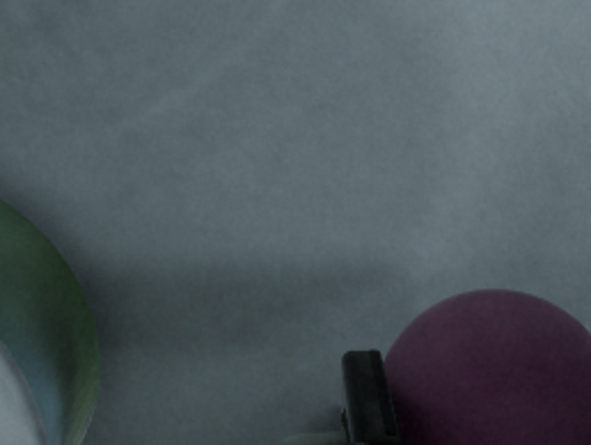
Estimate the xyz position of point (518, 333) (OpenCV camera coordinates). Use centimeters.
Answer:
(3.4, 1.7, 14.5)

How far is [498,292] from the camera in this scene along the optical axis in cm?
15.5

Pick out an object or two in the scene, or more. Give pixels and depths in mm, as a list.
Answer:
- purple ball (473, 404): 140 mm

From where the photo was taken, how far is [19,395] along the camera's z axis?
179mm

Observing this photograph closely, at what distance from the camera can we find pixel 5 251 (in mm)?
214

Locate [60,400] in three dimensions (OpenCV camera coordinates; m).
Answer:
(-0.050, 0.038, 0.206)

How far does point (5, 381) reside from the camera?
178 millimetres

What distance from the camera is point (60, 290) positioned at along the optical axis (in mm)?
227

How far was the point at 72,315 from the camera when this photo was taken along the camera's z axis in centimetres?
22.8

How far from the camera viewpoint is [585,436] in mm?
142

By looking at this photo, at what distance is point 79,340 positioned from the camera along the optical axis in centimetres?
22.7
